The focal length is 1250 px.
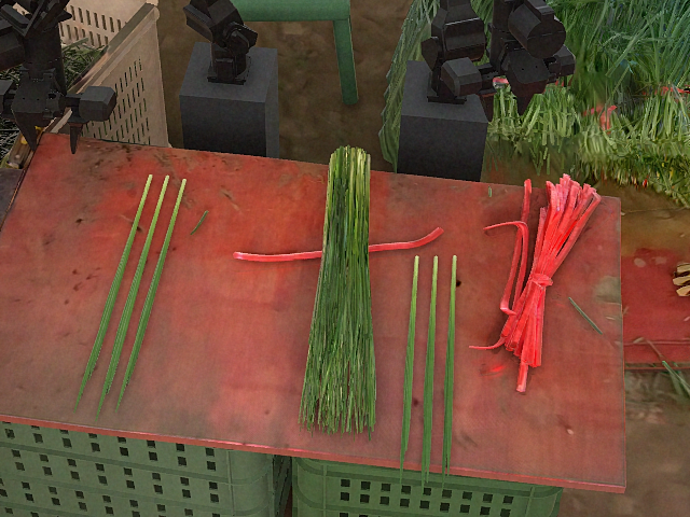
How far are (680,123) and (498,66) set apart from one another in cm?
69.2

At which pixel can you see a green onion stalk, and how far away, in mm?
(410, 365), 1646 mm

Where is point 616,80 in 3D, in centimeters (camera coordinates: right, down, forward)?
(51.3, -33.8, 235.5)

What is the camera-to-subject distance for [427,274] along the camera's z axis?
1.762 m

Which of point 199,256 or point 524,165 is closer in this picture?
point 199,256

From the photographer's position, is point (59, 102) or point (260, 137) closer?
point (59, 102)

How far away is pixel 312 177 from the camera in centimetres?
188.9

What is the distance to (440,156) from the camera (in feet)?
6.724

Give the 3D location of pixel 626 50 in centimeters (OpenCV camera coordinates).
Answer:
(53.4, -39.5, 235.8)

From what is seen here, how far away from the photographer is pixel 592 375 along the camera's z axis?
1.644m

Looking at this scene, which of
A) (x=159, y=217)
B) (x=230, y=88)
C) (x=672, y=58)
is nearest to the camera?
(x=159, y=217)

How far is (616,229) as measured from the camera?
5.984 ft

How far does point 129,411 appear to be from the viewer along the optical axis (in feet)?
5.221

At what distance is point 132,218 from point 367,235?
1.154 ft

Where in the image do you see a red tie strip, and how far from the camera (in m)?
(521,279), 1.748 m

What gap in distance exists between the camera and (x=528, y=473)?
1.541 metres

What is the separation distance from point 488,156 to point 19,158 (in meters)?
0.878

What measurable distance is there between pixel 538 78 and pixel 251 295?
0.494 meters

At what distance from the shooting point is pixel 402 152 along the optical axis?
6.731ft
